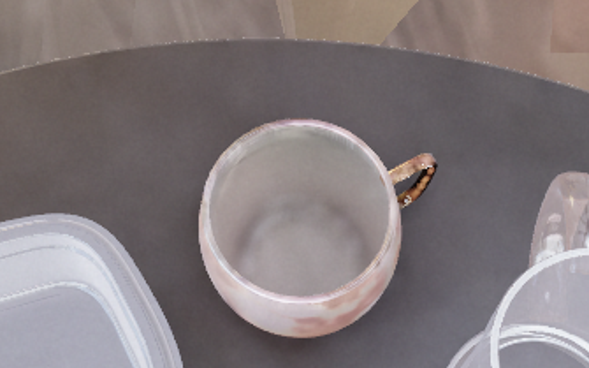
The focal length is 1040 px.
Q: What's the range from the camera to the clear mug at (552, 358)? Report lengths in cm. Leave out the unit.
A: 51.9
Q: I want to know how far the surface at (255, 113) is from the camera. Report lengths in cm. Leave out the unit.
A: 59.0
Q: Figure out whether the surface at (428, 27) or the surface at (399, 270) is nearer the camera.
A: surface at (399, 270)
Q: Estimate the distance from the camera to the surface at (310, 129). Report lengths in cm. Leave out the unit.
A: 49.0
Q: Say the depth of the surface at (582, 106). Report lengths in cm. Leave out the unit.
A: 59.0
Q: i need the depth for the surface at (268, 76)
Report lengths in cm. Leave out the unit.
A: 59.9
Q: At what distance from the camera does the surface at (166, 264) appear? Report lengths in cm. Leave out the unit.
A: 55.9
